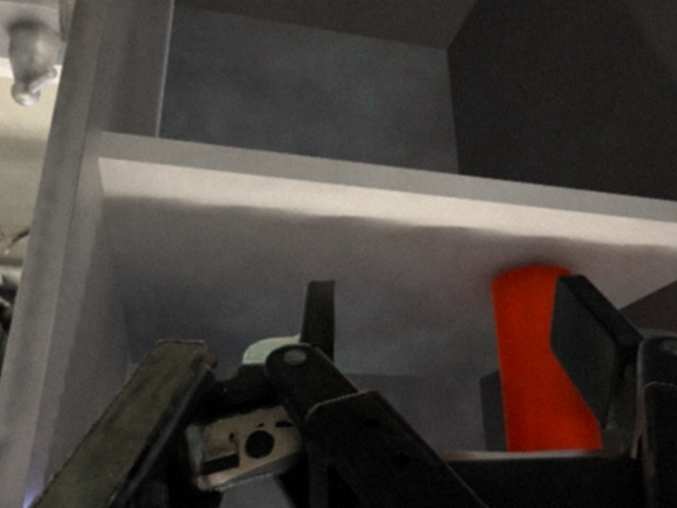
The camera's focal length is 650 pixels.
Let me know how far beyond the spot at [60, 121] the faucet handle at [37, 66] sits along the viewing direction. I need it in mm. Just the number. 245
Estimate the distance from the camera to the spot at [95, 273]. I need it in mm. Just the number. 206
If I'm looking through this camera, how far away is the spot at [542, 459] in mm? Just the number. 98
